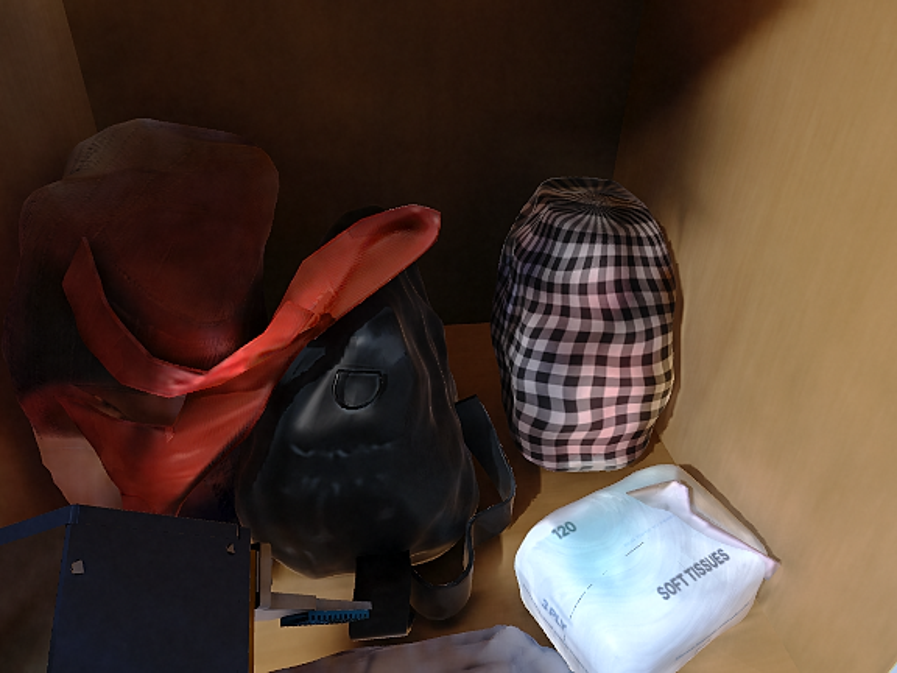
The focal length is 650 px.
how long the plaid bag at (612, 285) in real life
(in centimeters) Reply in plain English.
The length of the plaid bag at (612, 285) is about 24.2 cm.

What depth would a depth sensor at the camera report for the plaid bag at (612, 285) (centimeters)? Reply in plain English.
Relative to the camera, the plaid bag at (612, 285) sits at a depth of 47.8 cm.

